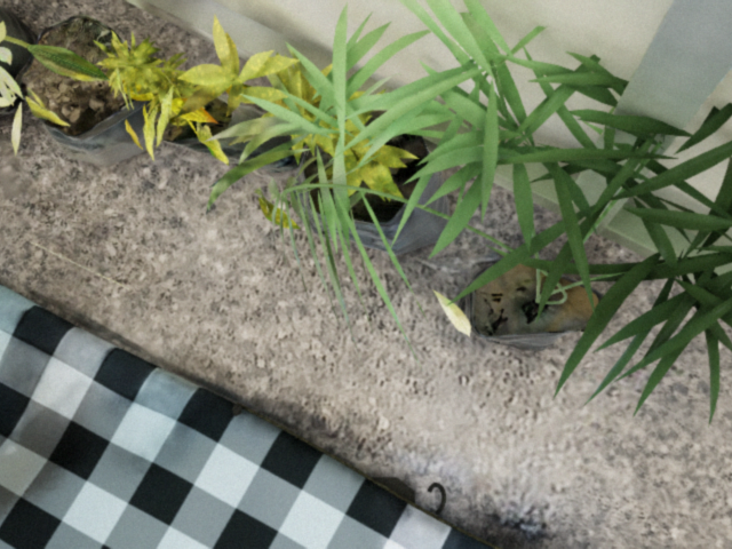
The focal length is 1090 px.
1. Judge whether the point at x=102, y=405 lies more than 50 centimetres away from the camera.
A. No
B. Yes
B
2. Distance of the point at x=208, y=496 relative to the point at x=311, y=533?
A. 6 centimetres
B. 11 centimetres
C. 1 centimetre
D. 3 centimetres
B
3. camera to the point at x=208, y=496 distance pls
A. 57 centimetres
B. 111 centimetres
C. 214 centimetres
B
4. Estimate the camera's range to the point at x=311, y=533.
A. 110 centimetres
B. 57 centimetres
C. 211 centimetres
A
5. Give the 3D distance separating the point at x=23, y=81 and the point at x=22, y=364.
A. 55 centimetres
B. 9 centimetres
C. 30 centimetres
D. 16 centimetres
C
6. What's the depth of the point at x=77, y=358 in this frame?
A. 248 centimetres
B. 114 centimetres
B
7. What depth does the camera see the point at x=22, y=364 at?
A. 58 centimetres
B. 114 centimetres
B
